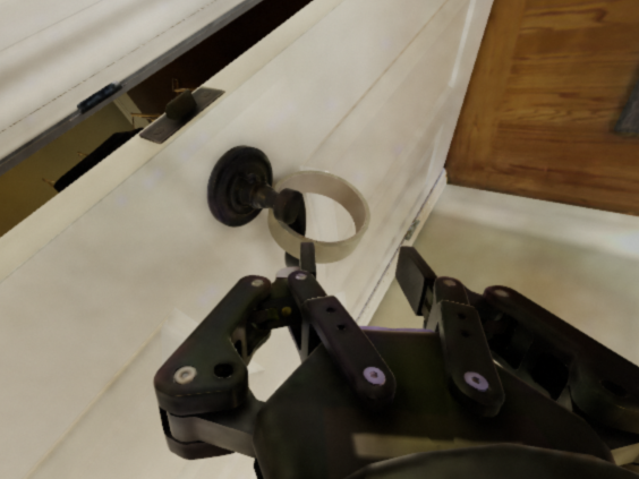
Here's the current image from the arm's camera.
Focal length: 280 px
Is pixel 349,100 less than 10 cm away from where the picture was taken? Write 1 for yes and 0 for no.
0

how far is it pixel 231,46 to pixel 348,348
Round it. Tell me briefly.
Just about 162 cm.

Distance of pixel 231,46 from the lens? Round it. Tell me briefly.
Roughly 132 cm from the viewpoint.

Estimate the camera's range to pixel 456,169. Round it. Answer in a sentence.
I'd say 120 cm.

Pick the nearer of pixel 590,246 and pixel 348,348. Answer in a sentence.
Pixel 348,348 is nearer.

Distance of pixel 417,37 from the lens? Round it. Tell me briefly.
Looks like 44 cm.

